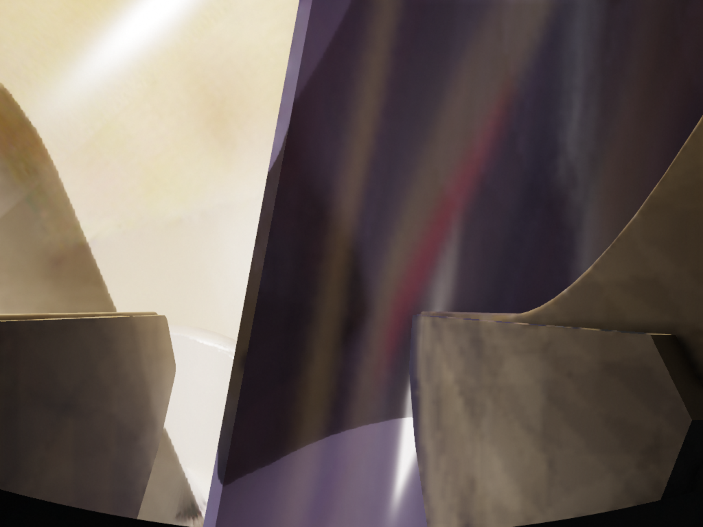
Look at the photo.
> At what distance from the camera does pixel (x=474, y=342) appear?
0.070 metres.
> Tell me the distance between the camera and pixel (x=443, y=523).
0.092 metres.
> In terms of distance to the camera, which is greater: pixel (x=35, y=209) or pixel (x=435, y=151)?
Pixel (x=35, y=209).
> please estimate depth for pixel (x=284, y=436)
0.139 metres.
> Say the depth of pixel (x=168, y=225).
0.189 metres.
> Please tell me the depth of pixel (x=173, y=98) as seen from the camera.
0.183 metres.
